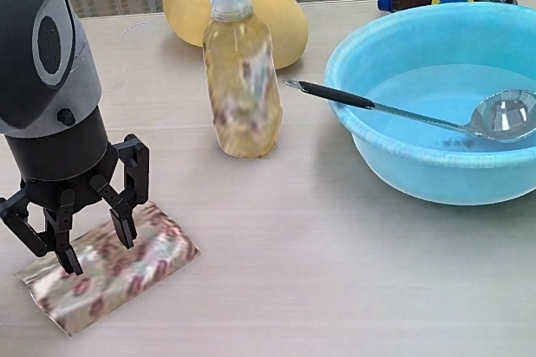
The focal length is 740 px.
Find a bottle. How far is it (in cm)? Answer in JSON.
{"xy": [238, 46], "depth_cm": 69.4}
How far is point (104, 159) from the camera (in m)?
0.609
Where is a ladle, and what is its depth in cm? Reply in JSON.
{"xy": [322, 90], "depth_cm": 65.9}
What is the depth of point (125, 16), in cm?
103.8
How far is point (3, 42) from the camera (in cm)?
38.9
